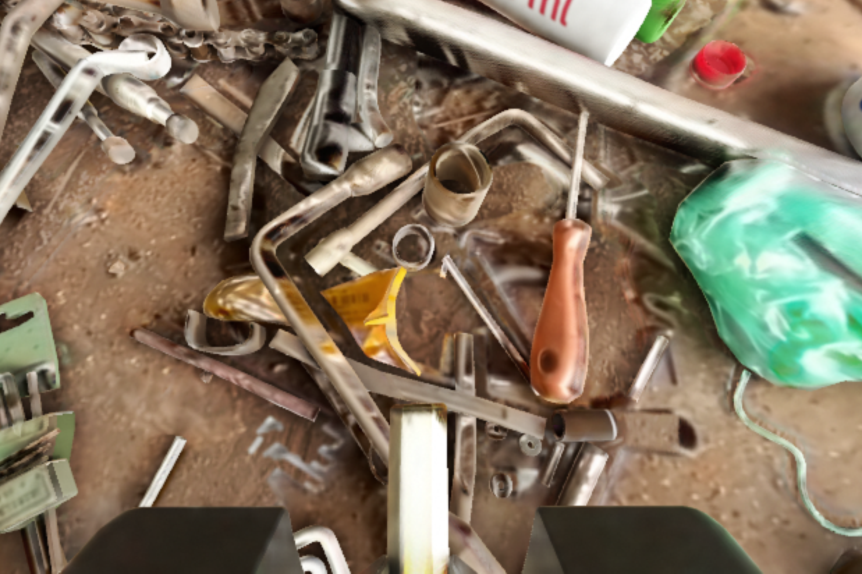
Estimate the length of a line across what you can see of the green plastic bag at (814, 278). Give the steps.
True size: about 13.6 cm
Edge pixels: (806, 391), (822, 181)
Size in pixels = sqrt((822 - 806)^2 + (391 - 181)^2) = 211 px
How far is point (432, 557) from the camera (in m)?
0.121
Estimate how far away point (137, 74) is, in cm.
25.4
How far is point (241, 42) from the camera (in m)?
0.275
